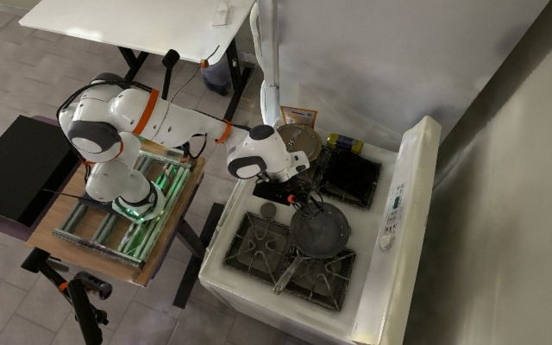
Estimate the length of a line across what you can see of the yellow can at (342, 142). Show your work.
True span ≈ 14.2 cm
Edges: (327, 138), (362, 148)
Apparent span = √((362 - 327)² + (148 - 138)²) = 36 px
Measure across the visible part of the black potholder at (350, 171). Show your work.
True span ≈ 17.2 cm
Edges: (333, 160), (370, 185)
Apparent span = √((370 - 333)² + (185 - 160)²) = 45 px
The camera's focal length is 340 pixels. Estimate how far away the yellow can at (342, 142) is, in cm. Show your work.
Distance = focal length · true span / apparent span = 340 · 14.2 / 36 = 134.1 cm
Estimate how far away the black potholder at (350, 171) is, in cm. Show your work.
Distance = focal length · true span / apparent span = 340 · 17.2 / 45 = 130.0 cm
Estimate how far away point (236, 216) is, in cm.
127.0
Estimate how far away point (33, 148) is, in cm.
162.0
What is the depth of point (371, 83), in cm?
121.2
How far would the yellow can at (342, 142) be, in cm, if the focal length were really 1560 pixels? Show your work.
Distance = focal length · true span / apparent span = 1560 · 14.2 / 36 = 615.3 cm
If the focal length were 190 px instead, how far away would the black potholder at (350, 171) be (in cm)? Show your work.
Distance = focal length · true span / apparent span = 190 · 17.2 / 45 = 72.6 cm
